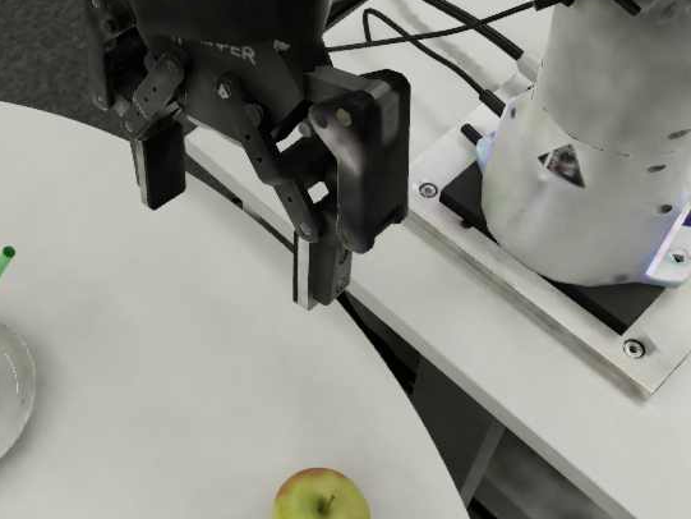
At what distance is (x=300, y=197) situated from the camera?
31.3 cm

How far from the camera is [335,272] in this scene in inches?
13.21

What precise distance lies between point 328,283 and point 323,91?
0.079m

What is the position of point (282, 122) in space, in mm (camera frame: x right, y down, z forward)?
(-22, -47, 305)

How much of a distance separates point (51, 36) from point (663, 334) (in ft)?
5.252

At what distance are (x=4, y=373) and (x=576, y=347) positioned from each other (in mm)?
449

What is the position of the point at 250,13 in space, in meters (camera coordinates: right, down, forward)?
(-0.029, -0.076, 0.268)

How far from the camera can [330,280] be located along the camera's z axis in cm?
33.7

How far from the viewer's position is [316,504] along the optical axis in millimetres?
626

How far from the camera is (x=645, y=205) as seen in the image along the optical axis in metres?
0.659

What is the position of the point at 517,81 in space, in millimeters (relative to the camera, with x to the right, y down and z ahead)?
(154, -166, 850)

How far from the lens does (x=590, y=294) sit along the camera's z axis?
2.362 ft

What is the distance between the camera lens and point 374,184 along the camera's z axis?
0.293 meters

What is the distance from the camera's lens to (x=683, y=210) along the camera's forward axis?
0.665m

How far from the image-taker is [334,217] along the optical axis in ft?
1.037
